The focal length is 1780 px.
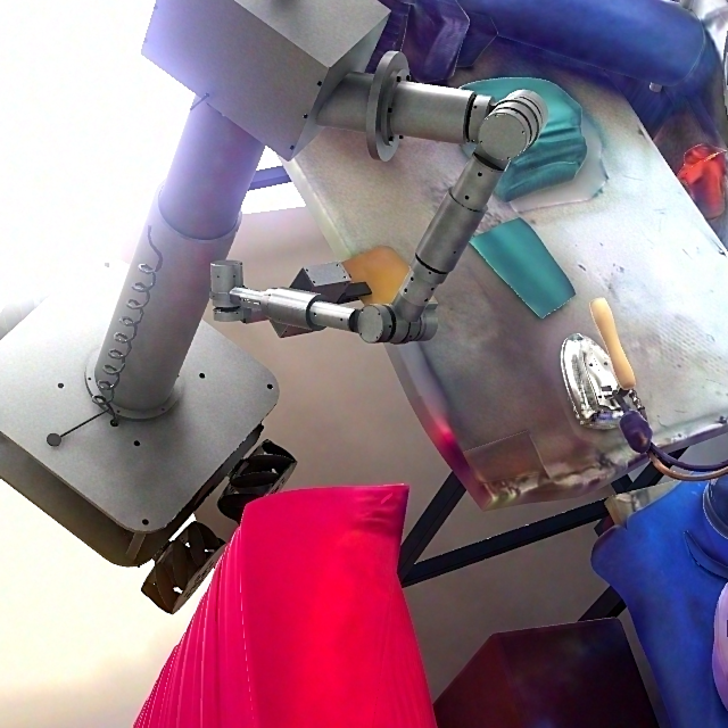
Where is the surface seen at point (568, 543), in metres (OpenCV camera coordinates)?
(0.457, 0.401, 3.984)

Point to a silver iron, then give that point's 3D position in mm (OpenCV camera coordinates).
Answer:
(590, 366), at (413, 5, 3242)

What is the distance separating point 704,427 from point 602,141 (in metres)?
0.68

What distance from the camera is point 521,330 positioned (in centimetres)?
329.5

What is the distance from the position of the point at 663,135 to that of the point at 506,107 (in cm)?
127.8

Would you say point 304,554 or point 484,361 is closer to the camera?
point 304,554

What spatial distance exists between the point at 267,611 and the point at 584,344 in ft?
2.71

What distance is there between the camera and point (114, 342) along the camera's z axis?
3333mm

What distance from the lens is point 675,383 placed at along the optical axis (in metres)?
3.34

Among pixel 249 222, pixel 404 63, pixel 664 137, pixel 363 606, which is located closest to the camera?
pixel 404 63

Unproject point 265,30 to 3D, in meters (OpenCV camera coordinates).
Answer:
(-0.144, -0.487, 2.598)

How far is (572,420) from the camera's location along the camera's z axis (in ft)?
10.54

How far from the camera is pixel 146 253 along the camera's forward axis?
122.51 inches

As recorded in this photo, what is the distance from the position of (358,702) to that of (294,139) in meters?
0.89

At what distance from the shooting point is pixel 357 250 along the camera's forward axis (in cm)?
327.9

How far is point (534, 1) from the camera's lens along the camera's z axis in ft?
11.76

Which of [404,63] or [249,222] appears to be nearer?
[404,63]

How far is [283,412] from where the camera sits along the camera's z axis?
3942 mm
